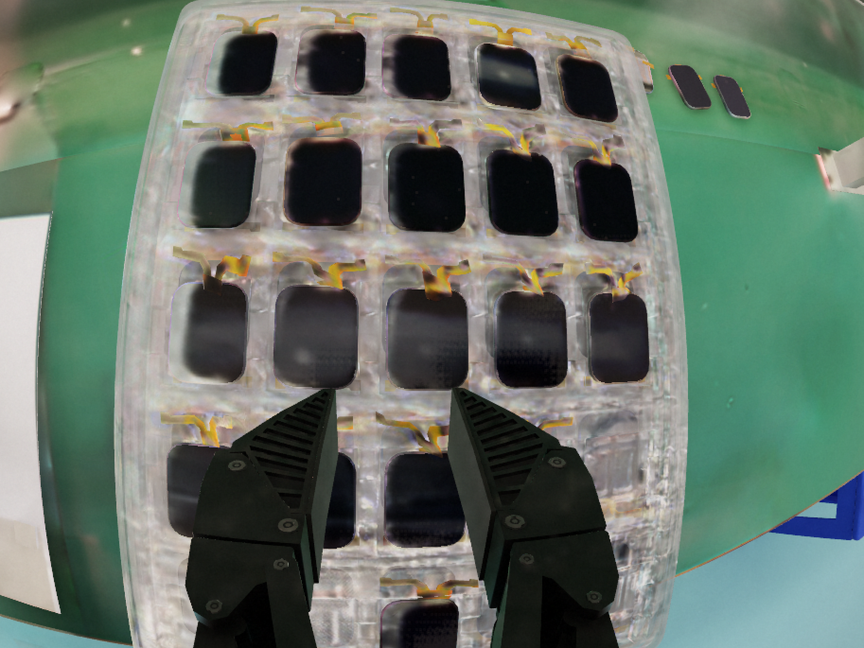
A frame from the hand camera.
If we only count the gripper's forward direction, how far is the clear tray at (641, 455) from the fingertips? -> 0.028 m along the approach axis.
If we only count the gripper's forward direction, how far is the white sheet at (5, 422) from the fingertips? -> 0.058 m along the approach axis.
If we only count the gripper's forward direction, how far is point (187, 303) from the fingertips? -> 0.044 m along the approach axis.
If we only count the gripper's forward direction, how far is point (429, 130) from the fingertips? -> 0.085 m along the approach axis.
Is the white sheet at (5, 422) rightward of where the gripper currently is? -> No.
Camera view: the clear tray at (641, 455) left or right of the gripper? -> Right!
